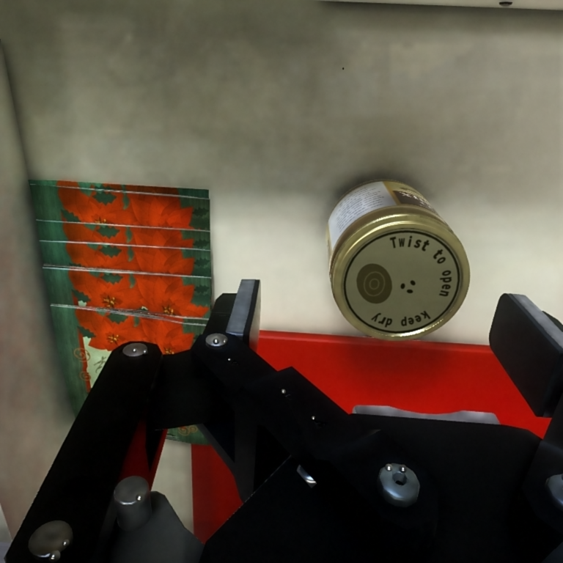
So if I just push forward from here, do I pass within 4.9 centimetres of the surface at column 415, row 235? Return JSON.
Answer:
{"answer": true}
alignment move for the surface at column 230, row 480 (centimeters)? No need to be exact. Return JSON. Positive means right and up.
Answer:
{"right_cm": -9, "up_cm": -27}
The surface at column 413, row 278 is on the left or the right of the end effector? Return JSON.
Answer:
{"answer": "right"}
